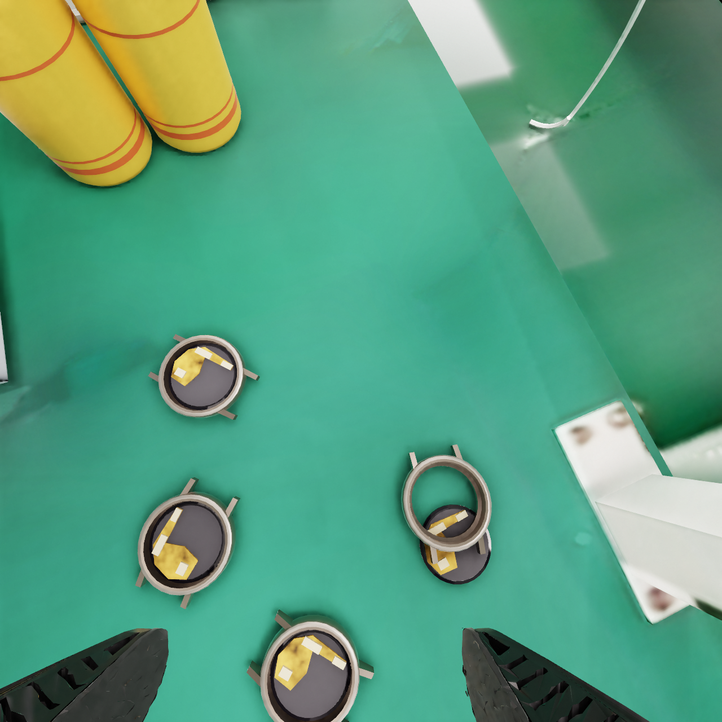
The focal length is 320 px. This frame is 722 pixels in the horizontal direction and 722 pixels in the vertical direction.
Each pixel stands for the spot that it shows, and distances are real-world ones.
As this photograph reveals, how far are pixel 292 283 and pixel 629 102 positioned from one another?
279 millimetres

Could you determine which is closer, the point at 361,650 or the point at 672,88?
the point at 361,650

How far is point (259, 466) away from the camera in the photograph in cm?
17.1

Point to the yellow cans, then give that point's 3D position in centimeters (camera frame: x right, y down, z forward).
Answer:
(175, 57), at (-9.0, -14.7, 15.7)

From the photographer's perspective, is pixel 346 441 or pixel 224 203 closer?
pixel 346 441

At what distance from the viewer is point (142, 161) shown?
20.0 centimetres

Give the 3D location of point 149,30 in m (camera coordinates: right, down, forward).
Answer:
(-0.094, -0.148, 0.145)

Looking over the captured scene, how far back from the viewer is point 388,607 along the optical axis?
16.0cm

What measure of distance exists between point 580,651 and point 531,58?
0.377 m

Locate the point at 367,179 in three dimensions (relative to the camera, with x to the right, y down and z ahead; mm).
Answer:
(4, -119, 212)

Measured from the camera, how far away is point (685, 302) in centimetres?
20.4

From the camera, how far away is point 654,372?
193mm

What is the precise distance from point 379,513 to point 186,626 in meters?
0.105

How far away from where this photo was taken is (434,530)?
0.537ft

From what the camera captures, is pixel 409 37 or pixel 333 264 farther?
pixel 409 37

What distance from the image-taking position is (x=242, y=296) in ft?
0.626

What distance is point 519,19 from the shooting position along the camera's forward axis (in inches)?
9.81

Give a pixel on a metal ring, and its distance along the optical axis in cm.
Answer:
(476, 527), 16.2 cm

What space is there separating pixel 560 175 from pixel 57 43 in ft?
0.914

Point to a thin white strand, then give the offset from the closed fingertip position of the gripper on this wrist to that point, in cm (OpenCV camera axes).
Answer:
(564, 122), offset (14.3, -21.2, 14.6)
